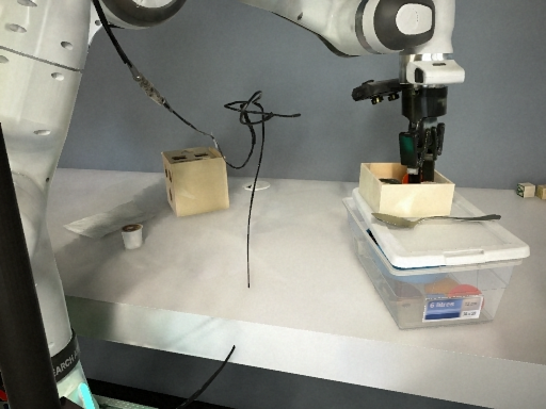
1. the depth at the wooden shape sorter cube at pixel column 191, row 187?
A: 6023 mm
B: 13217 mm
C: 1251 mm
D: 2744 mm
C
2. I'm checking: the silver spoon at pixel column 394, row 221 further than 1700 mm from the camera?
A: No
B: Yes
A
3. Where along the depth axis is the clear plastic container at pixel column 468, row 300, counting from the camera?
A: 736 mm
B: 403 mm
A
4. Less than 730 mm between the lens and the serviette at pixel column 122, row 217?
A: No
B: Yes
A
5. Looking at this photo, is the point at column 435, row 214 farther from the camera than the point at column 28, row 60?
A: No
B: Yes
B
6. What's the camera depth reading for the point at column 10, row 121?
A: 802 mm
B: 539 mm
B
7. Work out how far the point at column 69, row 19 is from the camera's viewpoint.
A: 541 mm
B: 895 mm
A
